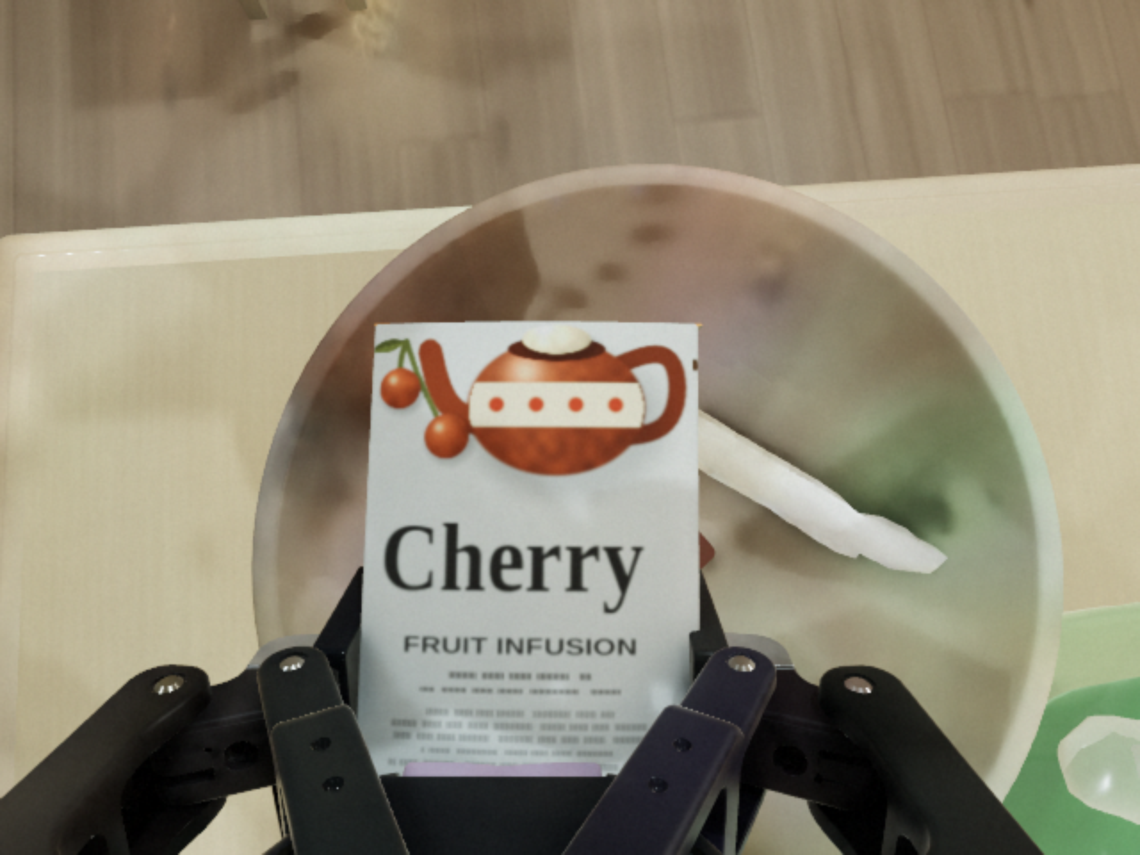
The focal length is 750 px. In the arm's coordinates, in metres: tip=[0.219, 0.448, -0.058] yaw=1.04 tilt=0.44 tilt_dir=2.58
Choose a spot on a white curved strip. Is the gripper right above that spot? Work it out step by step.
White curved strip: pixel (875, 540)
Where the gripper would land: (536, 585)
Offset right in the picture ≈ 0.142 m
Offset up in the picture ≈ 0.014 m
Picture right, in the arm's axes = (cos(yaw), sin(yaw)) = (cos(1.04), sin(1.04)) = (0.506, 0.862)
Picture up, in the arm's axes = (-sin(yaw), cos(yaw)) = (-0.862, 0.506)
Move = offset right × picture right + offset up × picture up = 0.142 × (0.506, 0.862) + 0.014 × (-0.862, 0.506) = (0.060, 0.129) m
Goal = tip + move = (0.219, 0.448) + (0.060, 0.129) = (0.279, 0.577) m
Length of the move = √(0.060² + 0.129²) = 0.142 m
Lined up (within 0.02 m)? 0.142 ≥ 0.02, so no
